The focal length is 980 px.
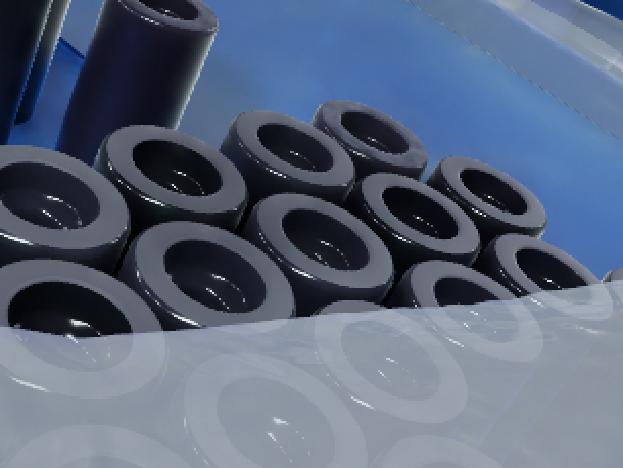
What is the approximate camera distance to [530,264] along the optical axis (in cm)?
38.7

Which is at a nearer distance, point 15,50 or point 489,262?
point 489,262

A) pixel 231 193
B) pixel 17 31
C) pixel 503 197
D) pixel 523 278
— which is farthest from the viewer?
pixel 503 197

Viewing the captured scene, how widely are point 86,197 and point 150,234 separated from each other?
0.080 ft

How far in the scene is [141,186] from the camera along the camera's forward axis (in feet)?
0.982

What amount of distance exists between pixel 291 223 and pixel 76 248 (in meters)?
0.091

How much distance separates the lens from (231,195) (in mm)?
318

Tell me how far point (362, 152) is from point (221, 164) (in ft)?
0.252

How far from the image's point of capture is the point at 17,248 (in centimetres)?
25.5

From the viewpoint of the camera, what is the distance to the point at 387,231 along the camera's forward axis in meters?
0.348

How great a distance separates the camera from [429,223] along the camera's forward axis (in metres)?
0.383

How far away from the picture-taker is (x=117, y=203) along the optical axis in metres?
0.286

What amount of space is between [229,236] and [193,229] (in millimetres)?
12

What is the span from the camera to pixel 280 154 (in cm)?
38.3

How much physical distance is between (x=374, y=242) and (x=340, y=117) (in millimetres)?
91

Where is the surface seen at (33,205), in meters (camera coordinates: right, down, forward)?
(-0.084, -0.009, 0.289)

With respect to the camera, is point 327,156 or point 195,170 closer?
point 195,170

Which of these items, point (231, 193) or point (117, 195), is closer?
point (117, 195)

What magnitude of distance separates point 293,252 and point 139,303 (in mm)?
66

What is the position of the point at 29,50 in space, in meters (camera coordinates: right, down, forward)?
(-0.121, -0.079, 0.410)

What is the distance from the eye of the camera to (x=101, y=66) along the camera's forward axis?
16.73 inches

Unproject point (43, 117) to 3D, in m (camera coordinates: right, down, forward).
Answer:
(-0.147, -0.064, 0.527)

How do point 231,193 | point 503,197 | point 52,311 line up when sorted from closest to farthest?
point 52,311 → point 231,193 → point 503,197
